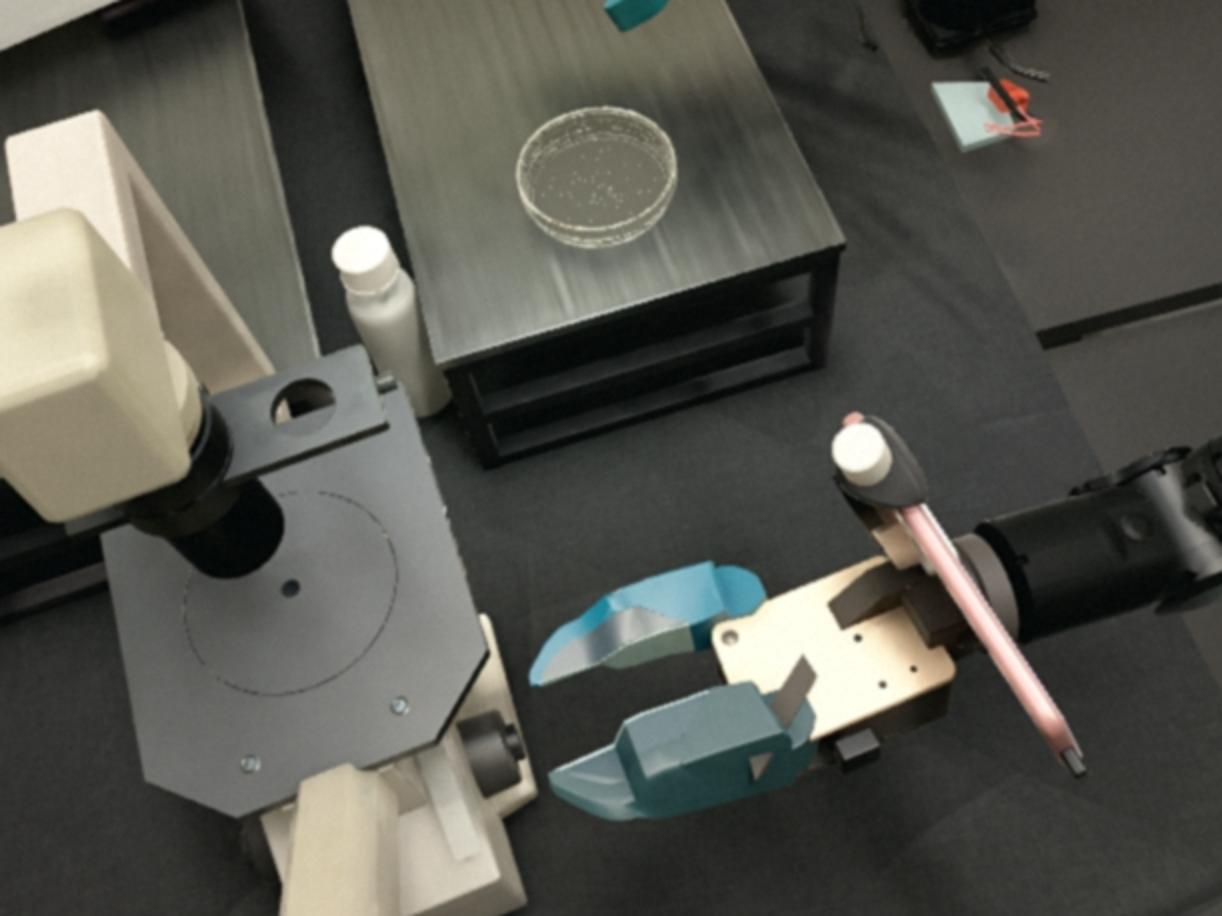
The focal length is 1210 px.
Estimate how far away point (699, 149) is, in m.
0.799
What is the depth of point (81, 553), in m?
0.846
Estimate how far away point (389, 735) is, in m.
0.579
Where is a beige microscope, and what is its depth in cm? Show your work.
Location: (287, 601)
Endpoints: (112, 605), (421, 437)
Size in the image = sqrt((421 - 112)^2 + (605 - 437)^2) = 352 px
Real size ≈ 17.7 cm
Depth = focal length * real size / size in the image = 1210 * 17.7 / 352 = 60.8 cm
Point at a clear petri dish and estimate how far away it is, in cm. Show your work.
Location: (585, 179)
Endpoints: (520, 189), (675, 158)
Size in the image = sqrt((675 - 520)^2 + (189 - 158)^2) = 158 px
Real size ≈ 10.0 cm
Depth = focal length * real size / size in the image = 1210 * 10.0 / 158 = 76.6 cm
